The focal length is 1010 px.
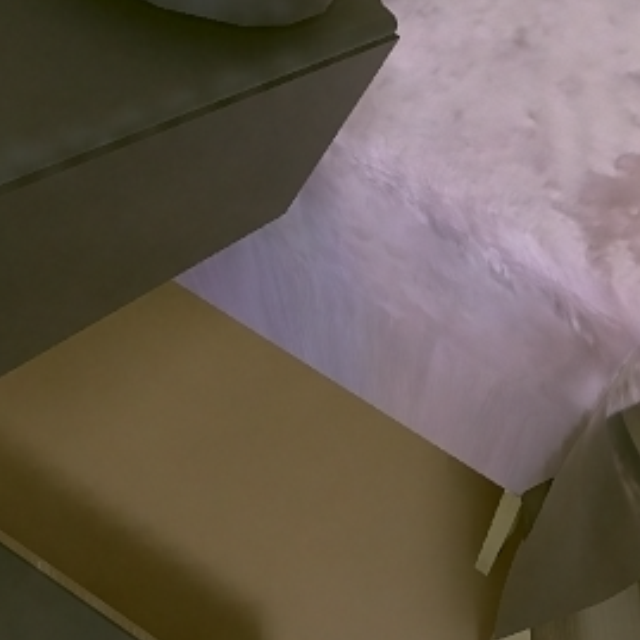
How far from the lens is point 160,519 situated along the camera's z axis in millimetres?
1079

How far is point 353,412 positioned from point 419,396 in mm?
551

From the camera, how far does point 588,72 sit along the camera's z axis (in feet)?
1.236

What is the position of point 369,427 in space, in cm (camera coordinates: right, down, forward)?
(5.6, 11.5, 109.9)

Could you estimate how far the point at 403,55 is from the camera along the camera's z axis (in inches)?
15.23

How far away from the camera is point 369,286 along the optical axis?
18.89 inches

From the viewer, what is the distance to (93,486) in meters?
1.098

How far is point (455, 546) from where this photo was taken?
1.043m

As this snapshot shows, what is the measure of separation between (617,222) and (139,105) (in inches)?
9.24

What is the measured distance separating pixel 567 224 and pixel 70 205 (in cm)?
23.2

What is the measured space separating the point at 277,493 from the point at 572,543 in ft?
2.153

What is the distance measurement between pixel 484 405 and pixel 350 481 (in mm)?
581

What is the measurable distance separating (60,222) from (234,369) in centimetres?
97.7

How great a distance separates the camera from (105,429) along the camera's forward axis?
44.16 inches

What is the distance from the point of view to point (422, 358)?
1.680ft

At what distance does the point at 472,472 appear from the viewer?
107.1 centimetres

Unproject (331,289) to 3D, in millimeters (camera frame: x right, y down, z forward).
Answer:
(7, -16, 512)

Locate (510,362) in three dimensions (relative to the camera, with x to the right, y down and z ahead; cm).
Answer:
(8.7, 1.9, 45.2)
